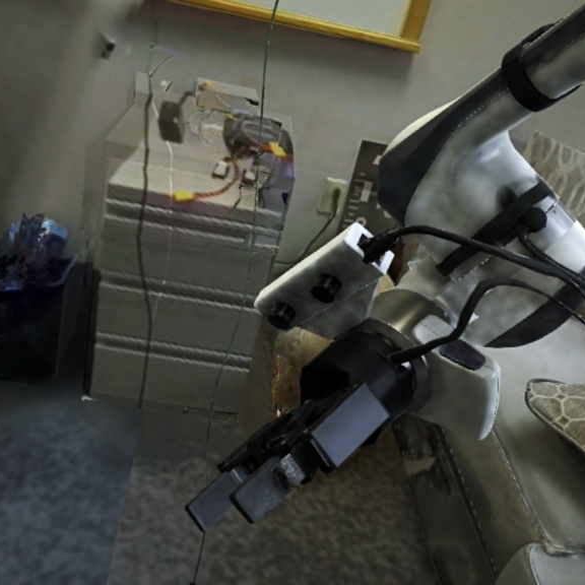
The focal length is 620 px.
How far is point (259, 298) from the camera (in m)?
0.512
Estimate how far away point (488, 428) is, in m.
0.447
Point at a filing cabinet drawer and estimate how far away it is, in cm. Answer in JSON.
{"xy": [140, 205], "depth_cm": 131.7}
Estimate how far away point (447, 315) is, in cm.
47.6
